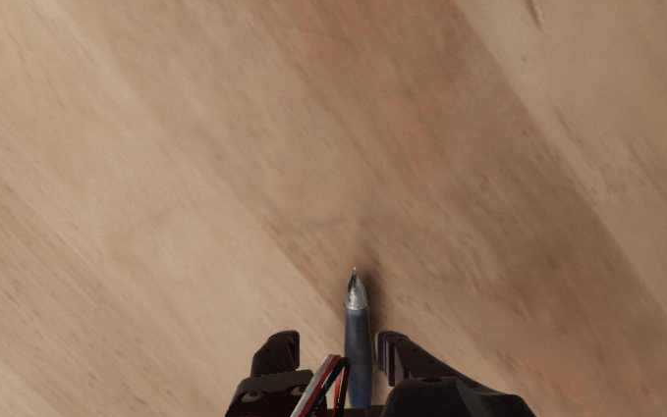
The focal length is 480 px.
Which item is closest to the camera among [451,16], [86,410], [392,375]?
[392,375]

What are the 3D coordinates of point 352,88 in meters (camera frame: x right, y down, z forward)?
(0.007, -0.048, 0.191)

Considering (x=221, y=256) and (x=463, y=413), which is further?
(x=221, y=256)

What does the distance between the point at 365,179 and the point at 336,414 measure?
0.121m

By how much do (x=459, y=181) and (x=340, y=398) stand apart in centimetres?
13.1

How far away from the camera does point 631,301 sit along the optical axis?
8.31 inches

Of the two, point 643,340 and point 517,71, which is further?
point 643,340

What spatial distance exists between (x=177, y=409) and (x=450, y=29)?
210 mm

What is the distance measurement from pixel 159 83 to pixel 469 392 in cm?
16.2

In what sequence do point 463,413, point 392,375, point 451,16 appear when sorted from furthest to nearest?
point 451,16
point 392,375
point 463,413

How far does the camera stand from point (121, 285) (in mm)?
214

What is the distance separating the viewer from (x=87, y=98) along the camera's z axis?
194 millimetres

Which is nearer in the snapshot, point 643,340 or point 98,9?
point 98,9

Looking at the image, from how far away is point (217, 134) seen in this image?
197 millimetres

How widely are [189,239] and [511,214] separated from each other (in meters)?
0.139

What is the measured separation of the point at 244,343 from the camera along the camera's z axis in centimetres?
21.9

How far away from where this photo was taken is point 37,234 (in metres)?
0.209

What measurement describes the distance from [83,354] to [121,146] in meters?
0.102

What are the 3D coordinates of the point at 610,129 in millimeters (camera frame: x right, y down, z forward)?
(112, -32, 193)

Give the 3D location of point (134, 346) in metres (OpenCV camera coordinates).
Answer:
(-0.093, 0.065, 0.221)

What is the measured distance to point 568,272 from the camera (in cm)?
20.8

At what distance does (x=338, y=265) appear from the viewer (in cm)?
20.9

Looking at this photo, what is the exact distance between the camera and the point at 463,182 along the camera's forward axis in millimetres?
200
